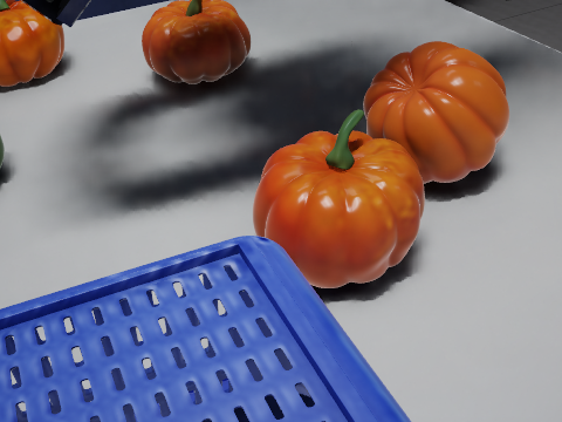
Relative to the camera, pixel 361,144 sits at a depth of 13.4 inches.
Measured from the camera, pixel 246,138 is 18.3 inches away.
From where the picture was taken, the orange pumpkin at 315,195 is about 12.2 inches away.
For pixel 534,220 versus pixel 259,412, closer to the camera is pixel 259,412.
Comparing pixel 556,315 and pixel 107,298, the smaller distance from the camera belongs to pixel 107,298.
